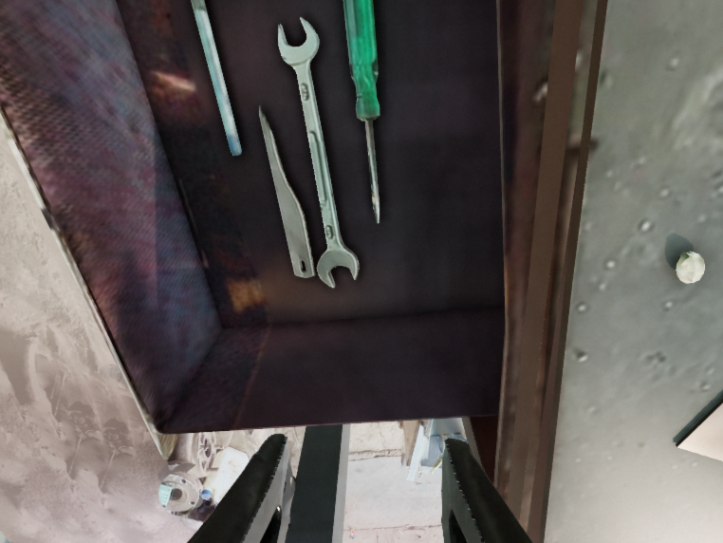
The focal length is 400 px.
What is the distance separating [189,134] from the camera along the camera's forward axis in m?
0.313

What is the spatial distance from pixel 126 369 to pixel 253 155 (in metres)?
0.181

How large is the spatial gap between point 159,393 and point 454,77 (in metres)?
0.313

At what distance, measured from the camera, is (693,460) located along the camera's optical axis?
15.6 centimetres

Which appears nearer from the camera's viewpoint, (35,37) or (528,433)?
(528,433)

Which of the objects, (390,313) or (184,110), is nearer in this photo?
(184,110)

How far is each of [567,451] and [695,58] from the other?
0.137m

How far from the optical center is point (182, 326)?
32.3cm

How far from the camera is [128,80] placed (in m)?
0.281

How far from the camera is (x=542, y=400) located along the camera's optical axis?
15.1cm

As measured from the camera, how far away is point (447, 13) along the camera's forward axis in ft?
0.889

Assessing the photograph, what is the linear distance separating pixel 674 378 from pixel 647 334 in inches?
0.93

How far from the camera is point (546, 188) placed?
12.5cm

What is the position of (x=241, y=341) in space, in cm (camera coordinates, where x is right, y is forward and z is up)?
(-11.3, 37.2, -6.6)

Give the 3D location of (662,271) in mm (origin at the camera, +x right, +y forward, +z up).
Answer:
(92, 120, 0)

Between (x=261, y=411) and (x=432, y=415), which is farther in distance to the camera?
(x=261, y=411)

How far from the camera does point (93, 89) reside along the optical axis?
0.245 m
